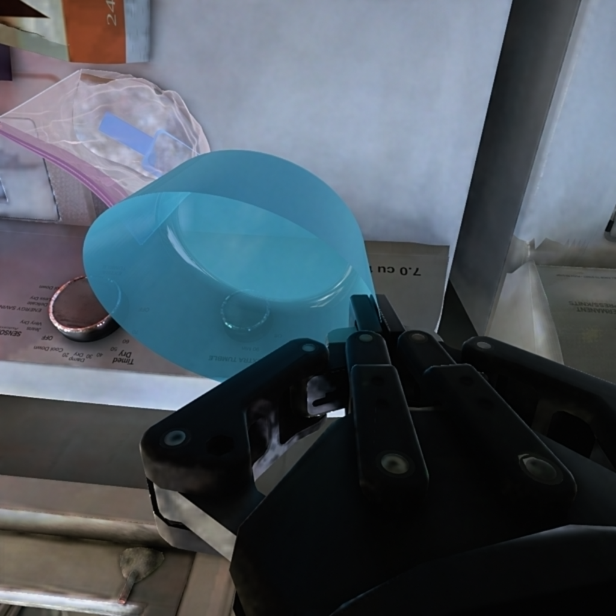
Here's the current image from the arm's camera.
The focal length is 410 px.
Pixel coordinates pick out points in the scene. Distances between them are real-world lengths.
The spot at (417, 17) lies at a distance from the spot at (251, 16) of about 15.0cm.
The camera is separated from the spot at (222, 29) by 37.7cm.
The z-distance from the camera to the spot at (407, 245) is 46.0cm.
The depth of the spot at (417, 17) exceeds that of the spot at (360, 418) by 27.7cm.
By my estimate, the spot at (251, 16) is 37.1cm from the camera.
